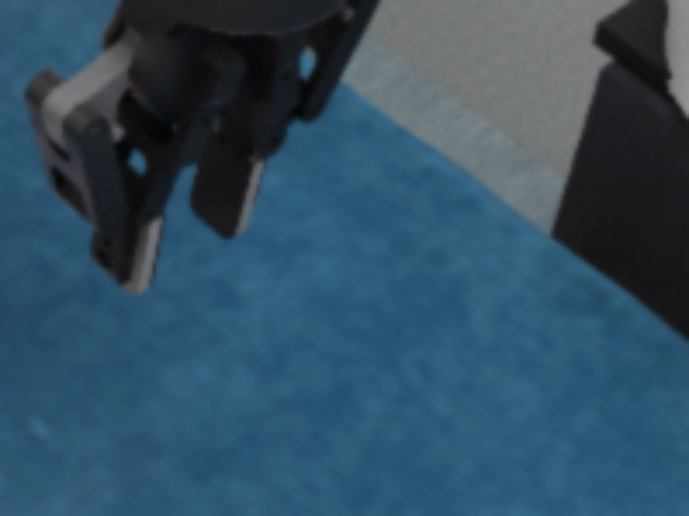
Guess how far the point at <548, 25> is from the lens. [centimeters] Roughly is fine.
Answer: 213
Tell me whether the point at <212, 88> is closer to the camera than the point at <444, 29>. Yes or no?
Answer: Yes.
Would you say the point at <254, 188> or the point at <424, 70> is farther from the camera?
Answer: point at <424, 70>
